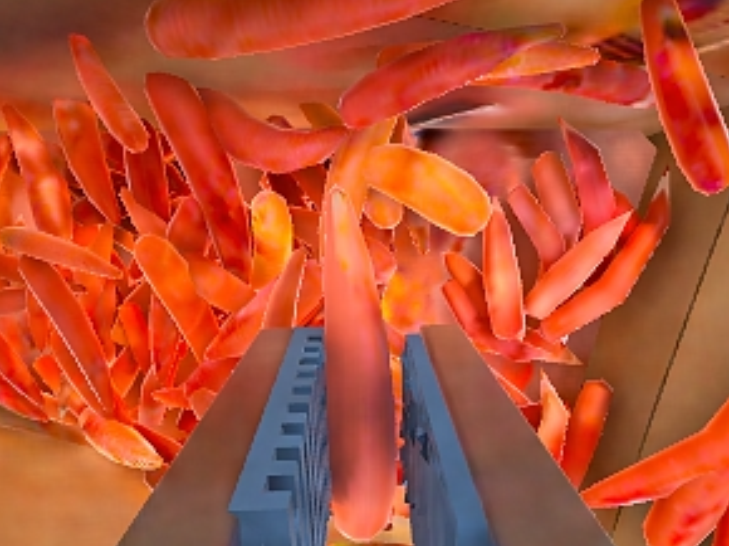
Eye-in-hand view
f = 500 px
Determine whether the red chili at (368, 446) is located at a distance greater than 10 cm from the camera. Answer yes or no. no
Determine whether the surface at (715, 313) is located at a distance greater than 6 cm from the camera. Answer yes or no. yes
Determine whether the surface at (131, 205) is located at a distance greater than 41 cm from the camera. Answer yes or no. no
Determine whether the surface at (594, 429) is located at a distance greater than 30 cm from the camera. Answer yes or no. no
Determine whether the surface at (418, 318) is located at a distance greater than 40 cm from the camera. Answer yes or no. no
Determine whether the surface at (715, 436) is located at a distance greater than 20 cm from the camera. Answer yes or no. no
